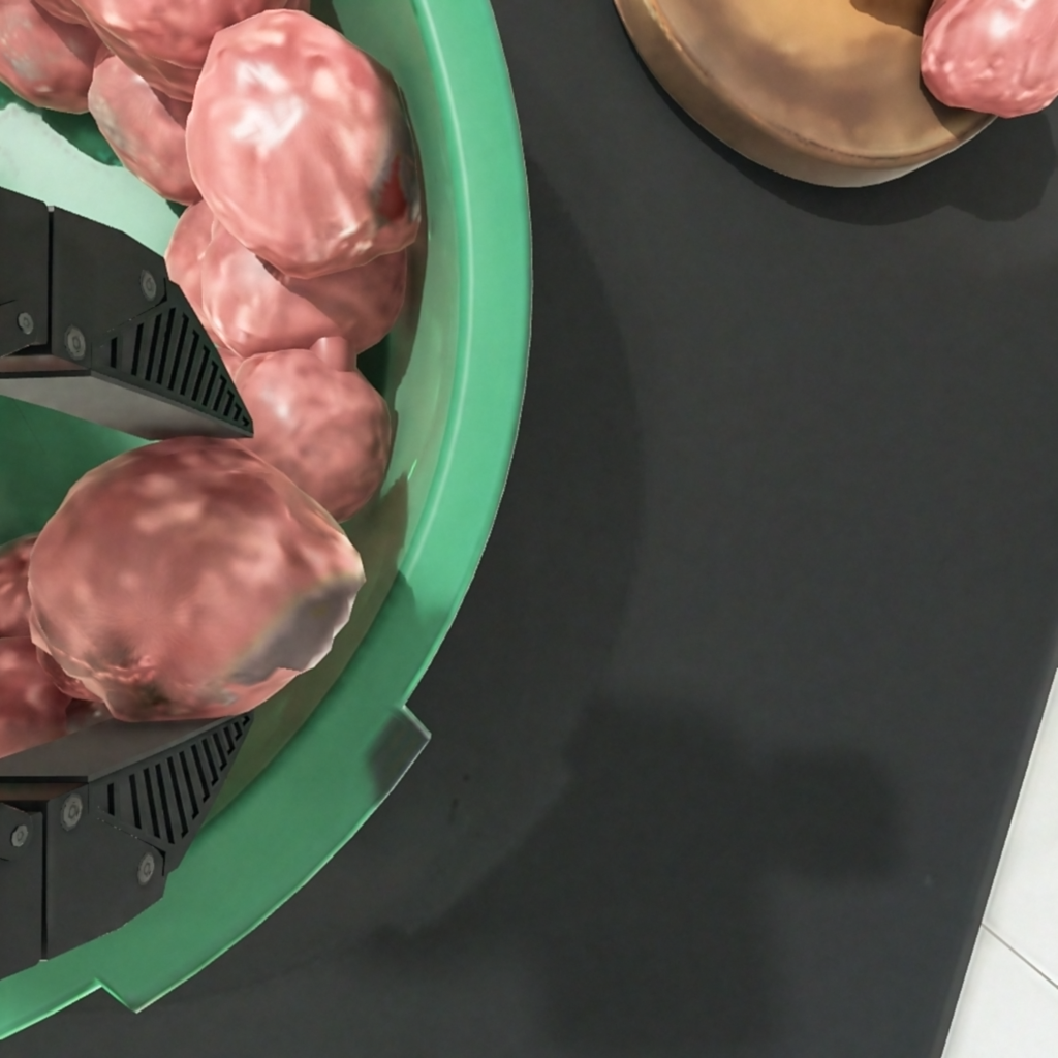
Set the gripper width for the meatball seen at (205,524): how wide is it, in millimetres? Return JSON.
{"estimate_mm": 61}
